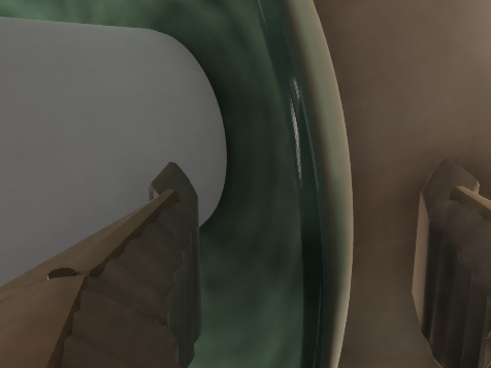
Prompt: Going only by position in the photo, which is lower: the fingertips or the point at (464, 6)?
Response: The fingertips are lower in the photo.

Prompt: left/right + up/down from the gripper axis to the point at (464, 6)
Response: Roughly 31 millimetres to the right and 43 millimetres up.

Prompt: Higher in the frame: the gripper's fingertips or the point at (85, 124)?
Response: The point at (85, 124) is higher in the frame.

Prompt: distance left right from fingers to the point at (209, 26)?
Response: Approximately 23 millimetres to the left.

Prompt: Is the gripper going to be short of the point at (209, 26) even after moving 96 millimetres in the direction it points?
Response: no

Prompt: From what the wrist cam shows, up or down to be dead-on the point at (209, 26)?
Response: It has to go up to point at the point at (209, 26).

